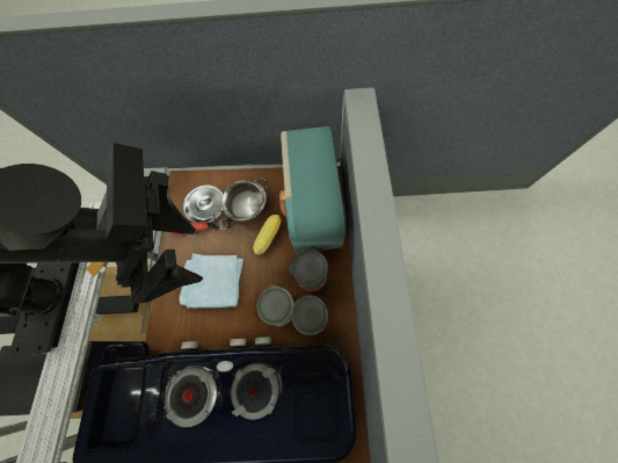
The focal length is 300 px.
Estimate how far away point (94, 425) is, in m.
0.485
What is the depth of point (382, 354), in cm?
35.5
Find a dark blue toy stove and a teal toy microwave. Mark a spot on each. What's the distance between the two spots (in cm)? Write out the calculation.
Dark blue toy stove: at (303, 389), depth ~ 49.2 cm
Teal toy microwave: at (319, 176), depth ~ 52.5 cm
Offset in the image plane ~ 34.6 cm
Depth offset = 52.5 - 49.2 = 3.3 cm
Total distance = sqrt(offset in the image plane**2 + depth offset**2) = sqrt(34.6**2 + 3.3**2) = 34.8 cm
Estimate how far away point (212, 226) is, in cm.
65.5
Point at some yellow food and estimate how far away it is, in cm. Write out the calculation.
Position in the image: (275, 222)
Edges: (257, 254), (276, 214)
Apparent size = sqrt((276 - 257)**2 + (254 - 214)**2) = 44 px
Physical size ~ 8.9 cm
Depth = focal length * physical size / apparent size = 300 * 8.9 / 44 = 60.7 cm
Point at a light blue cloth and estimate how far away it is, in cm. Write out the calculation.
Position in the image: (194, 295)
Edges: (209, 307), (212, 255)
Apparent size = sqrt((212 - 209)**2 + (307 - 255)**2) = 52 px
Physical size ~ 10.0 cm
Depth = focal length * physical size / apparent size = 300 * 10.0 / 52 = 57.7 cm
